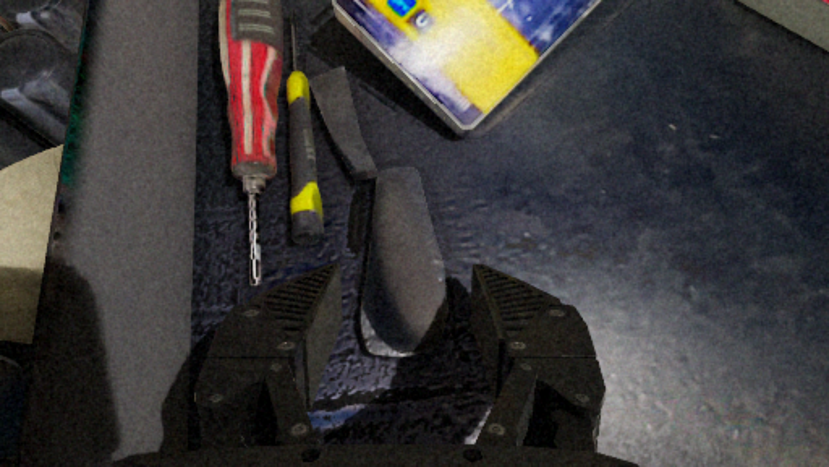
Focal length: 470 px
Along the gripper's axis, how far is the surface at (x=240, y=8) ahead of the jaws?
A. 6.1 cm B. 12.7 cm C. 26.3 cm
A.

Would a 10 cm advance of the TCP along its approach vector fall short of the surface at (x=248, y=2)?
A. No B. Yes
A.

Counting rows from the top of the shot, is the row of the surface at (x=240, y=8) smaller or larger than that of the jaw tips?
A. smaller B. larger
A.

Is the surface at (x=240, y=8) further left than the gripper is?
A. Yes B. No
A.

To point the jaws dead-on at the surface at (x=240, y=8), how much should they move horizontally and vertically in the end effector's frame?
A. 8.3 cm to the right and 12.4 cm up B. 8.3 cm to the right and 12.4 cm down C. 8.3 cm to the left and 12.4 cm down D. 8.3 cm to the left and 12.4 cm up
D.

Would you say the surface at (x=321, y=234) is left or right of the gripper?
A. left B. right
A.

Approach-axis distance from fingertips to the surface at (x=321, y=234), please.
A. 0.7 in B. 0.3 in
A.

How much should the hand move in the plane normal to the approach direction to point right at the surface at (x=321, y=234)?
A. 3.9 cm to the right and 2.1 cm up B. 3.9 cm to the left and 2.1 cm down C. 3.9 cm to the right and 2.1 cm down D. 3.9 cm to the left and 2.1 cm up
D.

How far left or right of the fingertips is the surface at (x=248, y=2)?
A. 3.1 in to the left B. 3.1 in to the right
A.

